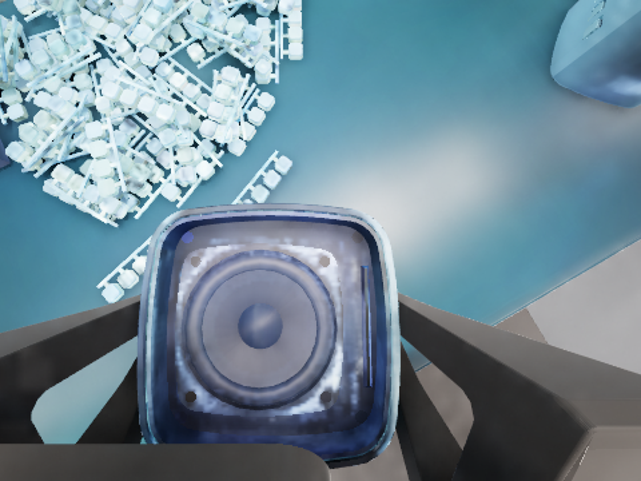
Operator: Pixel column 235, row 338 further away than pixel column 11, row 400?
Robot: yep
Operator: Check whether pixel column 460, row 70 lies at a greater depth than the blue speaker box near column 305, row 341.
Robot: yep
Operator: Looking at this photo, what's the depth of pixel column 397, row 181, in metres?
Robot: 0.206 m
Operator: what is distance of pixel column 369, row 362 to the camera
(in metres)
Robot: 0.088 m
Operator: Is distance camera to pixel column 406, row 226 smaller than 0.1 m?
Robot: nope
Operator: Depth estimate for pixel column 123, row 185, please. (in metres)
Robot: 0.166 m
Operator: Straight-line distance, the blue speaker box near column 305, row 341 to pixel column 397, row 181, in metres?
Robot: 0.152 m
